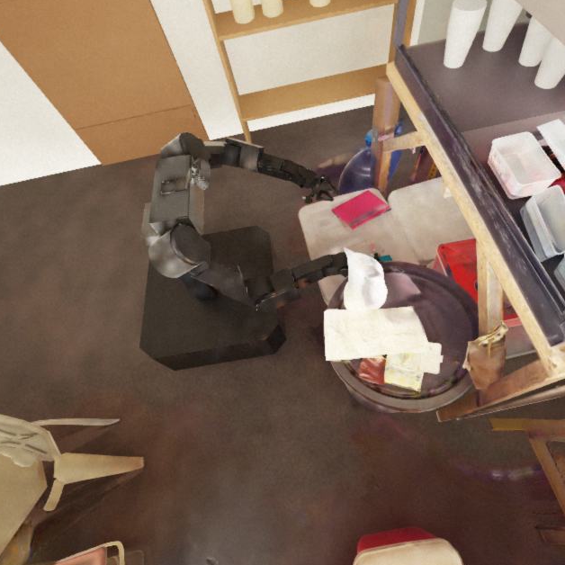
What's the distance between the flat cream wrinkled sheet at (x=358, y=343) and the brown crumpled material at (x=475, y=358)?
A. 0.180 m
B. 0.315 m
B
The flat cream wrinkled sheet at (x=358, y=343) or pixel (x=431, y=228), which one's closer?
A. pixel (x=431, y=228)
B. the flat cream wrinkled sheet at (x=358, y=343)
B
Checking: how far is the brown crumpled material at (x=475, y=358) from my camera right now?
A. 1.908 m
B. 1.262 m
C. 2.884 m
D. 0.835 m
D
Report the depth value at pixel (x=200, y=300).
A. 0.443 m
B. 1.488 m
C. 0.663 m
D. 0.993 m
B
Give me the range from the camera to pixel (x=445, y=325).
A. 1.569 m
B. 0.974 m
B
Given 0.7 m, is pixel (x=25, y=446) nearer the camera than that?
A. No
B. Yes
A
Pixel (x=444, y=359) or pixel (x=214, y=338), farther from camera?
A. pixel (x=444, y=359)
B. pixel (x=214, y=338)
B
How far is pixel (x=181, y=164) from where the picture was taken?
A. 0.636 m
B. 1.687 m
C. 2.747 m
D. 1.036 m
D
